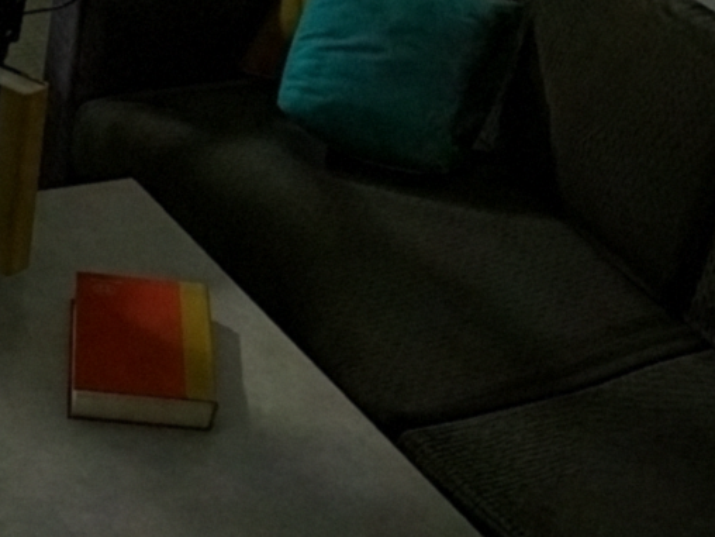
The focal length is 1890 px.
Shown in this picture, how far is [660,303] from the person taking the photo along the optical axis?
259.4 centimetres

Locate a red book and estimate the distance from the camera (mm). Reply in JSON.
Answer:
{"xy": [162, 341], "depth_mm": 2138}

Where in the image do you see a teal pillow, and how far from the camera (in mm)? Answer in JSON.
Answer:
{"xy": [418, 92], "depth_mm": 2691}

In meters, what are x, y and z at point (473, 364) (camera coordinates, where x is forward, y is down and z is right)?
(2.422, 0.122, 0.147)

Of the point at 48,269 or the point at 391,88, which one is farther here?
the point at 391,88

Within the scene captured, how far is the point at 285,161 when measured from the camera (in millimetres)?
2687

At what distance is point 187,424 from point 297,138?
77.6 centimetres

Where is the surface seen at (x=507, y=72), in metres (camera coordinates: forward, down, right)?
(2.821, -0.290, 0.222)

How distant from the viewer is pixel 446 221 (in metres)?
2.65

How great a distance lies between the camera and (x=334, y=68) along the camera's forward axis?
2673 mm

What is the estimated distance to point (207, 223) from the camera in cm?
257.1

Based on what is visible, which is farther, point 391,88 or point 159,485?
point 391,88

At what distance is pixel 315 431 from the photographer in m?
2.12

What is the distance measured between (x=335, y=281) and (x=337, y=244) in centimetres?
7.7

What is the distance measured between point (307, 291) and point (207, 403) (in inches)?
16.66

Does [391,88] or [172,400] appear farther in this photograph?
[391,88]

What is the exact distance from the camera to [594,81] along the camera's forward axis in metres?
2.68

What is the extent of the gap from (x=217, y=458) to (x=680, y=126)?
2.848 feet

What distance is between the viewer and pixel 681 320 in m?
2.59
